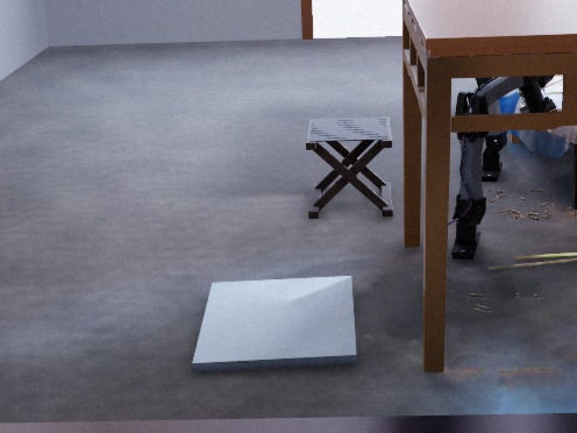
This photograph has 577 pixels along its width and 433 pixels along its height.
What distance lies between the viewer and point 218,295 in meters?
3.134

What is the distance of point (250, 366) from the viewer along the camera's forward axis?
2738 mm

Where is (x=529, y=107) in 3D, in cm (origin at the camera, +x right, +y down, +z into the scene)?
(75.5, -34.0, 350.3)

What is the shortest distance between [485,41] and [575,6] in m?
0.471

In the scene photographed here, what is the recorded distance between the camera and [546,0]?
2.878 m

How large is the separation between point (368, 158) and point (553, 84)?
870mm

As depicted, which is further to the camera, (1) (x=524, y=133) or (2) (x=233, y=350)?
(1) (x=524, y=133)

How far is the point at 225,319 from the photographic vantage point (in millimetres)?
2972

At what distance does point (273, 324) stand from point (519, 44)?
98.6 centimetres

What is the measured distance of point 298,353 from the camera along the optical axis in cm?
275.7

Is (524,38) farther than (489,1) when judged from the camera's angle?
No

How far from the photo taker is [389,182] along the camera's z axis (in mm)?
4070

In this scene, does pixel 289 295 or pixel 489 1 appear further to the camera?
pixel 289 295

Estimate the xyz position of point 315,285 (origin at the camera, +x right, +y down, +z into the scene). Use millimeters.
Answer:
(77, 195, 3167)

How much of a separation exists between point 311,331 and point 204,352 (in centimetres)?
28.5

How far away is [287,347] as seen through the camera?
9.159 feet

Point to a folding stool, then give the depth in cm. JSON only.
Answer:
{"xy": [317, 132], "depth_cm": 382.9}

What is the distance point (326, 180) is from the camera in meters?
4.014

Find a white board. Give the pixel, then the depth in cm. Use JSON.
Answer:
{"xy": [289, 327], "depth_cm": 290.4}
